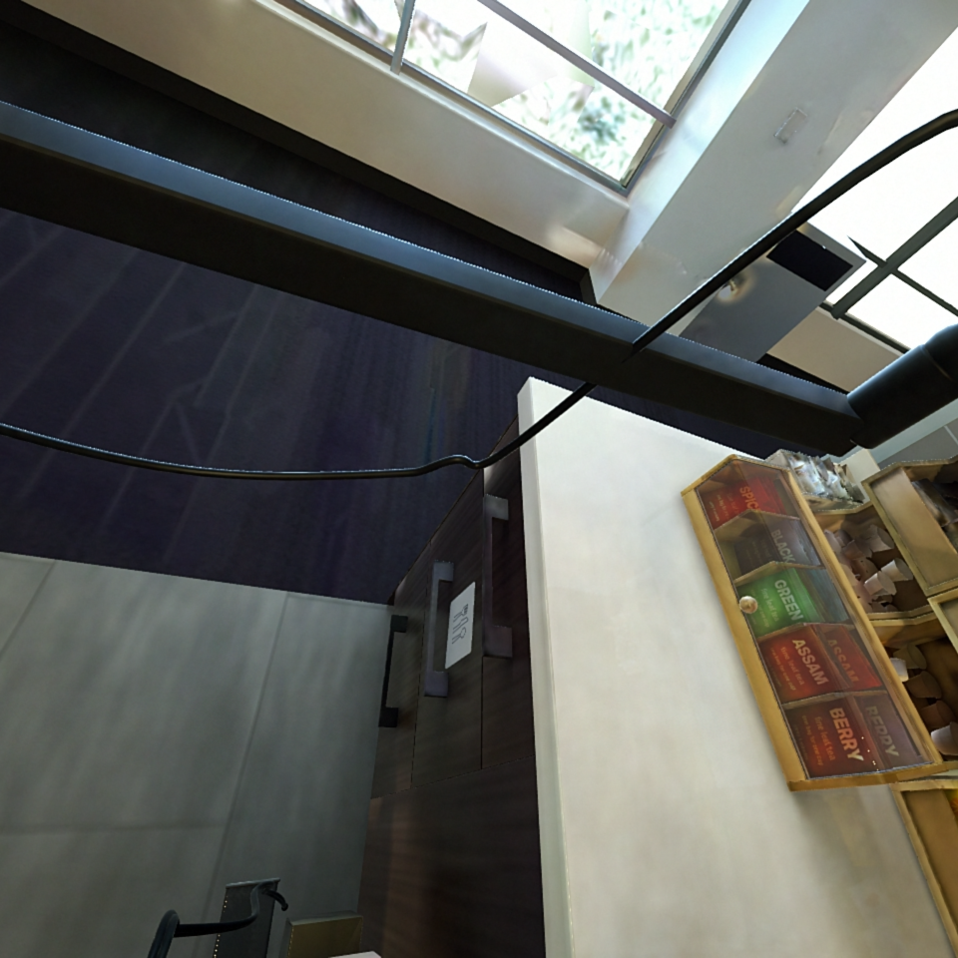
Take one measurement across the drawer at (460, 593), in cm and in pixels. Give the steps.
True size: about 44.2 cm
Edge pixels: (446, 779), (469, 485)
Apparent size = sqrt((469 - 446)^2 + (779 - 485)^2) = 295 px
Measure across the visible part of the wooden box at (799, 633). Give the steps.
True size: about 15.1 cm
Edge pixels: (742, 664), (859, 602)
Apparent size = sqrt((859 - 742)^2 + (664 - 602)^2) = 132 px
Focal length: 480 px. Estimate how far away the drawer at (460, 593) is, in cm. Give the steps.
Distance = focal length * true size / apparent size = 480 * 44.2 / 295 = 71.9 cm
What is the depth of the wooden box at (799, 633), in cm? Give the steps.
Distance = focal length * true size / apparent size = 480 * 15.1 / 132 = 54.9 cm
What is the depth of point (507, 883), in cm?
44.8
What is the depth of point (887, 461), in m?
0.790
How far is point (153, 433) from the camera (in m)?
1.256
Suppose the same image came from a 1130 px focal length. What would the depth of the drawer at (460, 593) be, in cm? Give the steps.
Distance = focal length * true size / apparent size = 1130 * 44.2 / 295 = 169.3 cm
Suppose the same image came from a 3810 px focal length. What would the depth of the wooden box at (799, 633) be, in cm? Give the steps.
Distance = focal length * true size / apparent size = 3810 * 15.1 / 132 = 435.8 cm
